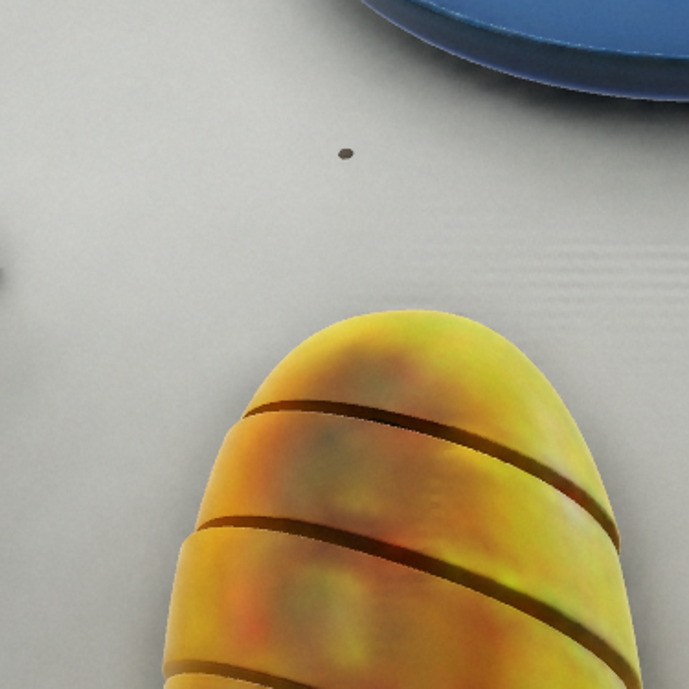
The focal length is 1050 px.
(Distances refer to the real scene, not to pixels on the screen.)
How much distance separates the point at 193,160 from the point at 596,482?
0.465 ft

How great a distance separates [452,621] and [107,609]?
3.12 inches

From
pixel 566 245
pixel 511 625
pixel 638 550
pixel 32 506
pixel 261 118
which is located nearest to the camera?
pixel 511 625

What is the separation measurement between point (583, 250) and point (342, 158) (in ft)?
0.214

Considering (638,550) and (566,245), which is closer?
(638,550)

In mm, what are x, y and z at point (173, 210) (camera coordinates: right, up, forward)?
(-41, 32, 260)

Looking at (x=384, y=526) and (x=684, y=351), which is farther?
(x=684, y=351)

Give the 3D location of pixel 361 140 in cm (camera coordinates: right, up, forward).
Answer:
(0.4, 5.1, 26.7)

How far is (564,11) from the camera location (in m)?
0.282

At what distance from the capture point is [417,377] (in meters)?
0.179

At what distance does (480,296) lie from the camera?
0.233 meters

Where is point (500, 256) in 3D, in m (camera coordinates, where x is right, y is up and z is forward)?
(0.035, 0.020, 0.239)

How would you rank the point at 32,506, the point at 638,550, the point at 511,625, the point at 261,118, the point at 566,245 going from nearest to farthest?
the point at 511,625
the point at 638,550
the point at 32,506
the point at 566,245
the point at 261,118

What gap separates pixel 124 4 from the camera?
0.312m

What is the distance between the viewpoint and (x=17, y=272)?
0.830 feet

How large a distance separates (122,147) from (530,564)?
16.9cm

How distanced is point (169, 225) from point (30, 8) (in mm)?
103

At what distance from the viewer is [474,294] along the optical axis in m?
0.233

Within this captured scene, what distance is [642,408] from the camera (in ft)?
0.691

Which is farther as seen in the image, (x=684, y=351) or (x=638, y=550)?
(x=684, y=351)

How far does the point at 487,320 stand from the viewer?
0.229 metres

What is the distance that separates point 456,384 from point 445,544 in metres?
0.033

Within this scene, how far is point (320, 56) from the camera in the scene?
28.9cm
